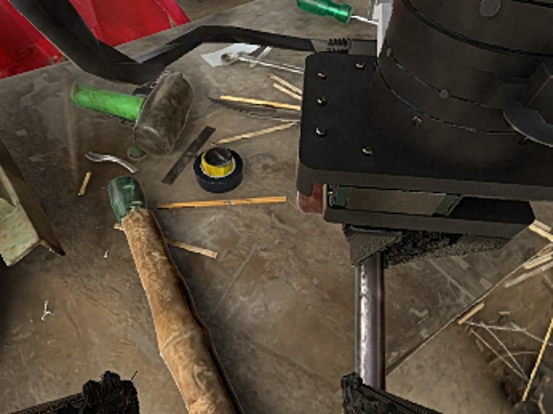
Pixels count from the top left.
How far does the green handled mallet near <167, 98> lie from the point of view of this shot?
39.4 cm

Could you work out the distance between the green handled mallet near <167, 98> and the spot at pixel <405, 306>?
34.6 cm

please estimate depth for the spot at pixel <79, 251>
31.5 cm

